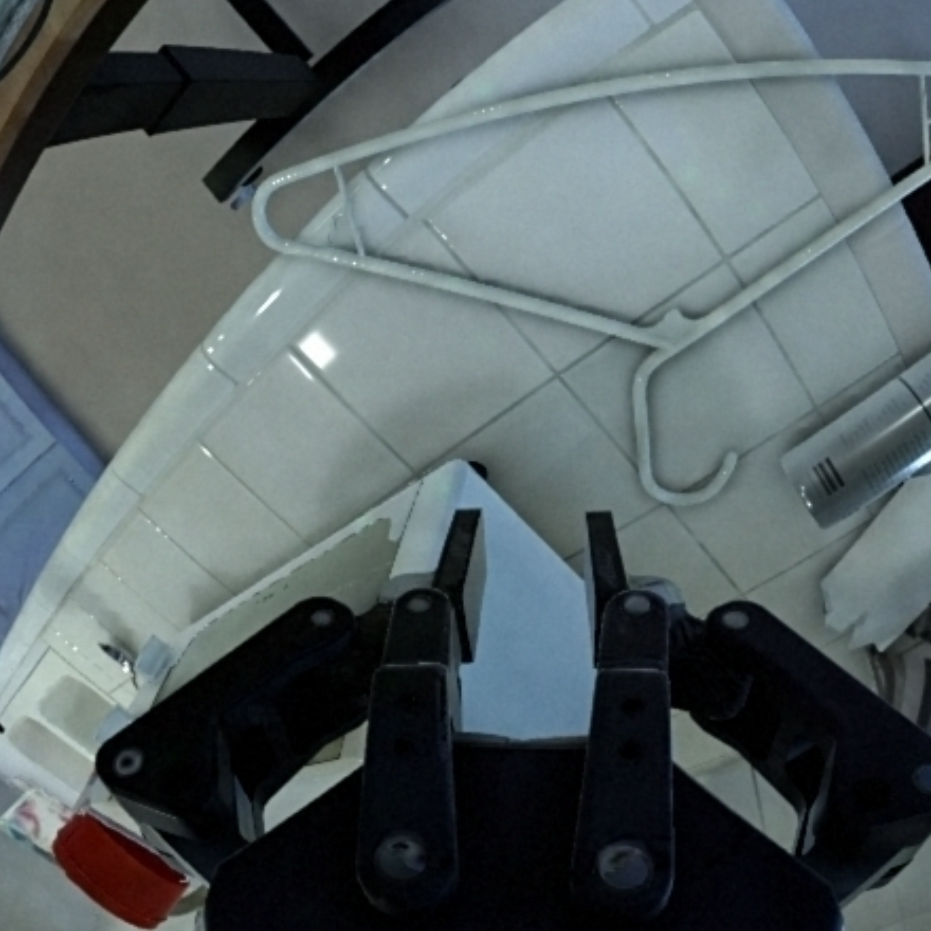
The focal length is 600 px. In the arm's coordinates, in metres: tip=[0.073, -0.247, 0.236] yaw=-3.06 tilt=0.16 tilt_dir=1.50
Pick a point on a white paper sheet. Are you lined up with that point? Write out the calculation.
White paper sheet: pixel (927, 521)
Spot straight below the gripper: (551, 316)
Gap right in the picture ≈ 0.257 m
Gap up in the picture ≈ -0.129 m
Picture right, in the arm's axes = (cos(yaw), sin(yaw)) = (cos(-3.06), sin(-3.06)) = (-0.997, -0.082)
Picture up, in the arm's axes = (-sin(yaw), cos(yaw)) = (0.082, -0.997)
Move = gap right × picture right + gap up × picture up = 0.257 × (-0.997, -0.082) + (-0.129) × (0.082, -0.997) = (-0.267, 0.108) m
New position = tip + move = (0.073, -0.247) + (-0.267, 0.108) = (-0.194, -0.139) m
Length of the move = √((-0.267)² + 0.108²) = 0.288 m
Lined up (within 0.02 m)? 0.288 ≥ 0.02, so no
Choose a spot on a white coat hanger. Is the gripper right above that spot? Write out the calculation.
White coat hanger: pixel (669, 339)
Spot straight below the gripper: (551, 316)
Gap right in the picture ≈ 0.062 m
Gap up in the picture ≈ -0.012 m
Picture right, in the arm's axes = (cos(yaw), sin(yaw)) = (cos(-3.06), sin(-3.06)) = (-0.997, -0.082)
Picture up, in the arm's axes = (-sin(yaw), cos(yaw)) = (0.082, -0.997)
Move = gap right × picture right + gap up × picture up = 0.062 × (-0.997, -0.082) + (-0.012) × (0.082, -0.997) = (-0.063, 0.007) m
New position = tip + move = (0.073, -0.247) + (-0.063, 0.007) = (0.010, -0.240) m
Length of the move = √((-0.063)² + 0.007²) = 0.063 m
Lined up (within 0.02 m)? 0.063 ≥ 0.02, so no
